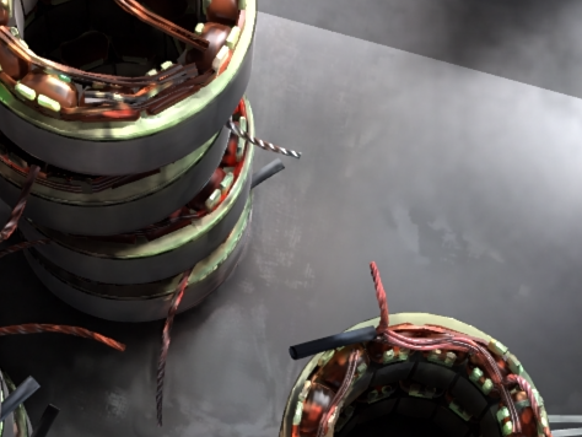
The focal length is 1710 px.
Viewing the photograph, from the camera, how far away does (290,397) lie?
75.6 cm

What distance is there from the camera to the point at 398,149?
2.985 ft

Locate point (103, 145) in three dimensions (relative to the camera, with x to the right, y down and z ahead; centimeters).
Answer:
(-7.4, -2.9, 67.3)

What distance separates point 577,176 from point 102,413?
0.917ft

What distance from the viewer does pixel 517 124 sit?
0.918 metres

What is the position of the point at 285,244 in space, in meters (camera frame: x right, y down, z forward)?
(-0.003, 0.014, 0.889)

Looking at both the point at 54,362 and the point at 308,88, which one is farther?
the point at 308,88

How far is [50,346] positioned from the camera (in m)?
0.864

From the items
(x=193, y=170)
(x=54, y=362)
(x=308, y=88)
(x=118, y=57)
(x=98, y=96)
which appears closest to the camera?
(x=98, y=96)

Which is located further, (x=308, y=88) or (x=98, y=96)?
(x=308, y=88)

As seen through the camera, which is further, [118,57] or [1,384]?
[118,57]

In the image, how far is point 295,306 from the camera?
34.56 inches

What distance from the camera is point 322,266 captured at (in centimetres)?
88.6

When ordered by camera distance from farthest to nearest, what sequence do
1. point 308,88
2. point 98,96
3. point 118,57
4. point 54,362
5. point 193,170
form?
point 308,88 > point 54,362 > point 118,57 > point 193,170 > point 98,96

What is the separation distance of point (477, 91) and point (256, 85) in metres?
0.120

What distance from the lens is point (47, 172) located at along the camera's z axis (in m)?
0.720

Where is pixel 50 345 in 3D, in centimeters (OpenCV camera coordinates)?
(-12.1, 6.4, 86.4)

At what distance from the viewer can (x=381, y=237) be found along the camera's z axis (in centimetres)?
89.3

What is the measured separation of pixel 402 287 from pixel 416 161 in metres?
0.071

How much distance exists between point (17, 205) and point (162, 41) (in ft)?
0.365

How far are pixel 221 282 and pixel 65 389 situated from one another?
3.71 inches

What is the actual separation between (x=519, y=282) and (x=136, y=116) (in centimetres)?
29.3

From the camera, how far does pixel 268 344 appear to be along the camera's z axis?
0.871 meters
